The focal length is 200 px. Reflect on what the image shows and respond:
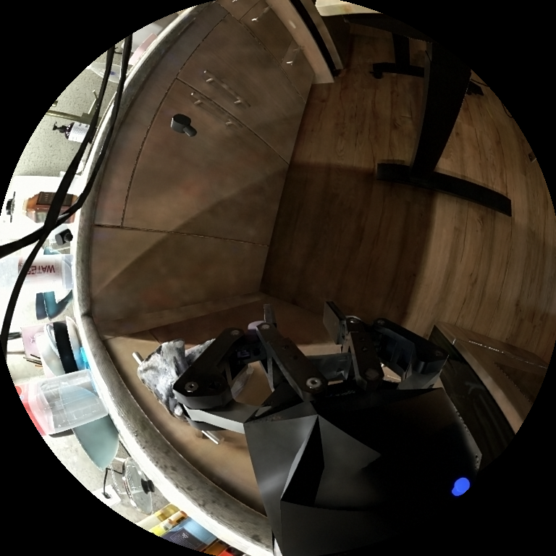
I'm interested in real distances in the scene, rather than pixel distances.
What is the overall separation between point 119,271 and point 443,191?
3.532ft

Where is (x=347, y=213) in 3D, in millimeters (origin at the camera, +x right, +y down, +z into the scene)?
(309, -286, 809)

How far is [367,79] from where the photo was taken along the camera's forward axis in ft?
2.082

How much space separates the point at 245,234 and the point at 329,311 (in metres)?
0.614

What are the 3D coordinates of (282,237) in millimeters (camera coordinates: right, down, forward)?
(24, -205, 970)

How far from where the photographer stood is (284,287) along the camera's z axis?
980 mm

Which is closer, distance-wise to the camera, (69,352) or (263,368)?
(263,368)

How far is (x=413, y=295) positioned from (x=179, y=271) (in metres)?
0.875

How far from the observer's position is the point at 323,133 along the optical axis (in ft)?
2.673

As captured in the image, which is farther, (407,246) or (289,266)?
(289,266)

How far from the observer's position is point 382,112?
64.8cm

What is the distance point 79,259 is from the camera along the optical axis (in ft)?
0.797

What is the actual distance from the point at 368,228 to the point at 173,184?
2.450 ft

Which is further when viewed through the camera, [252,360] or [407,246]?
[407,246]

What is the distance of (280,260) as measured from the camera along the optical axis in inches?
38.72

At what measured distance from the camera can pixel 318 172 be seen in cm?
85.4

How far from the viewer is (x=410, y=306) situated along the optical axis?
698 mm
